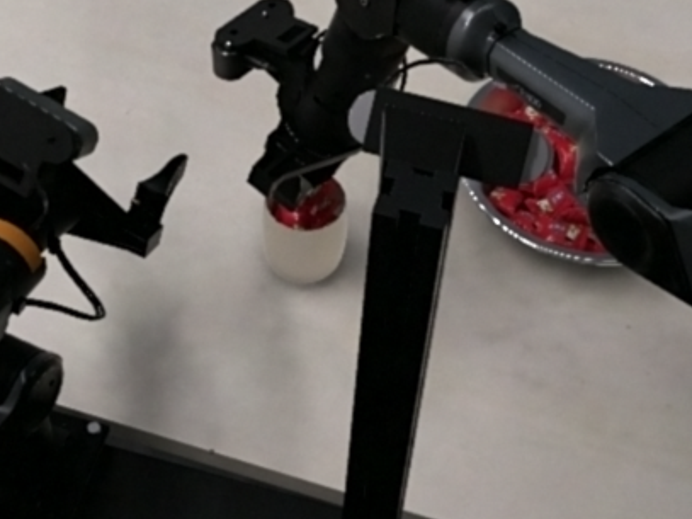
Question: The surface at column 97, row 455 from the surface at column 672, row 135, distance? Report lengths in millimetres.
Answer: 513 mm

Question: The surface at column 352, row 45 from the surface at column 323, row 123, distance? Report lengths in millimetres.
Answer: 80 mm

Question: The surface at column 296, row 113 from the surface at column 512, row 85, distance? Report lengths in millimetres.
Answer: 228 mm

